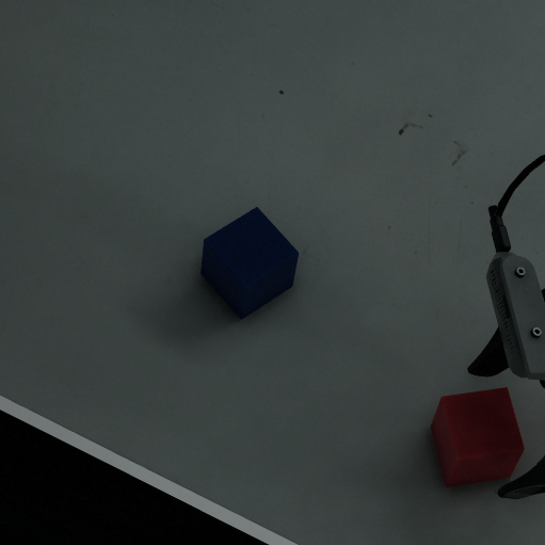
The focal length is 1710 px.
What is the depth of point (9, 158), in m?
1.313
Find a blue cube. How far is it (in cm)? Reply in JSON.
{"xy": [237, 257], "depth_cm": 125.0}
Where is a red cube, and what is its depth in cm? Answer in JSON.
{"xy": [468, 432], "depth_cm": 121.4}
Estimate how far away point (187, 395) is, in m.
1.241
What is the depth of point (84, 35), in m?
1.386
